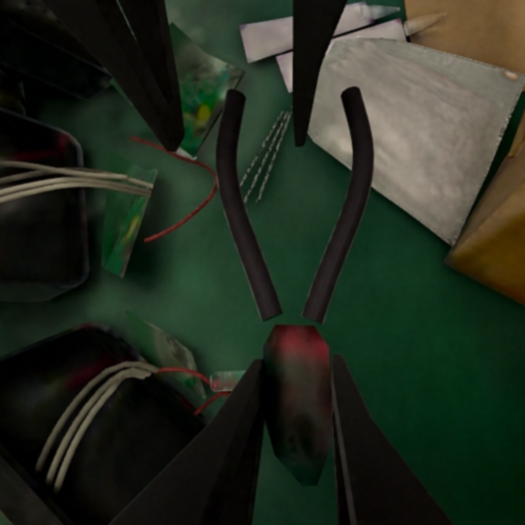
[request] Is the white glue tube at pixel (x=256, y=36) right of the gripper or left of it?
[reply] Should be left.
[request] What's the distance from my viewpoint to the white glue tube at pixel (x=256, y=36)?
[reply] Estimated at 33.3 cm.
[request] How far forward until the jaws are level with the glue tube at pixel (x=412, y=25)?
[reply] 29.6 cm.
[request] Where's the glue tube at pixel (x=412, y=25) relative to the claw, left or right?
[reply] I'd say right.
